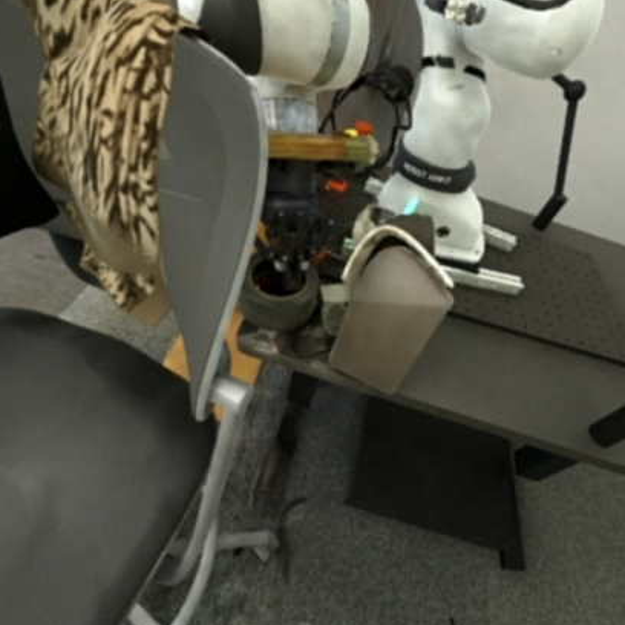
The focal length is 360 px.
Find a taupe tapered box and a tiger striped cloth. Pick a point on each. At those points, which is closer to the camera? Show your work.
Taupe tapered box: pixel (374, 350), depth ≈ 42.0 cm
Tiger striped cloth: pixel (101, 28), depth ≈ 24.0 cm
Comparison: 24.0 < 42.0
Closer: tiger striped cloth
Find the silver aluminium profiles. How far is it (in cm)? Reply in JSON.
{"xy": [498, 284], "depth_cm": 63.4}
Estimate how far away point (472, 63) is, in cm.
50.0
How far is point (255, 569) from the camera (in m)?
0.97
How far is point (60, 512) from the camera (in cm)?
38.0
